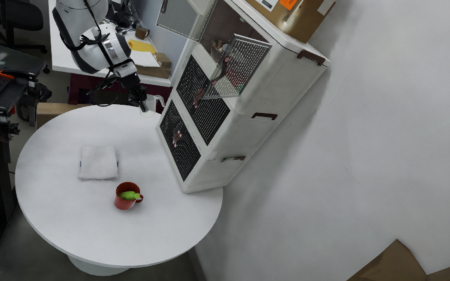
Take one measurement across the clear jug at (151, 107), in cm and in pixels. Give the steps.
True span: about 10.6 cm
Edge pixels: (151, 94), (151, 116)
Span in pixels = 116 - 94 = 22 px
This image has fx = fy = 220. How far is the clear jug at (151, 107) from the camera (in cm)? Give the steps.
Distance = focal length * true span / span in pixels = 220 * 10.6 / 22 = 106.0 cm
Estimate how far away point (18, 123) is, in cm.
73.1
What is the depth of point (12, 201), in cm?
119.3
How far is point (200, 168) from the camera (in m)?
0.990
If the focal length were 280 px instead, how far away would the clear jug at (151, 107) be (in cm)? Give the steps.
Distance = focal length * true span / span in pixels = 280 * 10.6 / 22 = 134.9 cm
